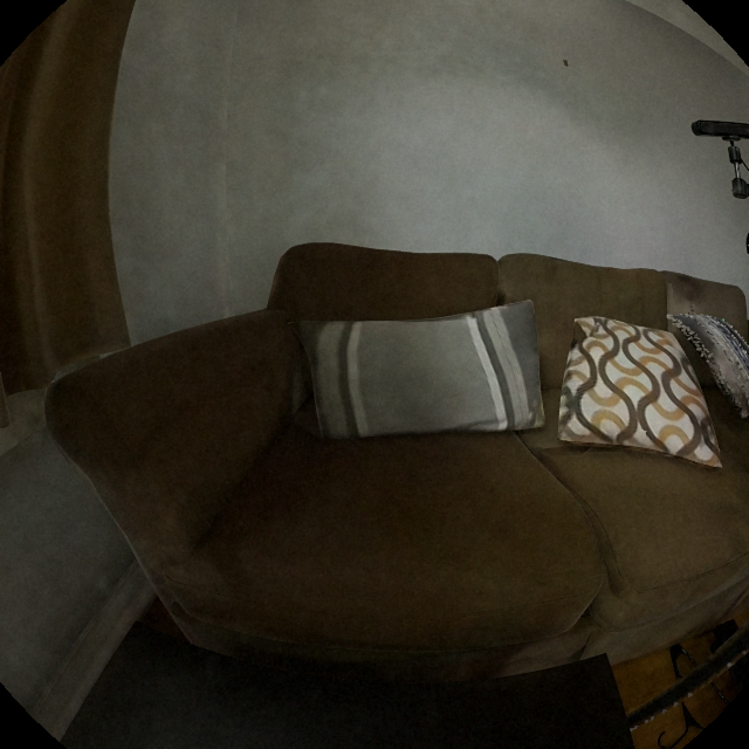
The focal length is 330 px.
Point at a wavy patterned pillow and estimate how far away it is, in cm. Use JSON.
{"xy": [636, 412], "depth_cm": 55.1}
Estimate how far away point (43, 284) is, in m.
0.334
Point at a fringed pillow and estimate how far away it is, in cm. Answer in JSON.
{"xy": [733, 368], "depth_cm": 55.7}
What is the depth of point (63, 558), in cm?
43.1
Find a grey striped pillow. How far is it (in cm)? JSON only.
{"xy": [382, 397], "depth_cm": 74.0}
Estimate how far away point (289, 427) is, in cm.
80.8
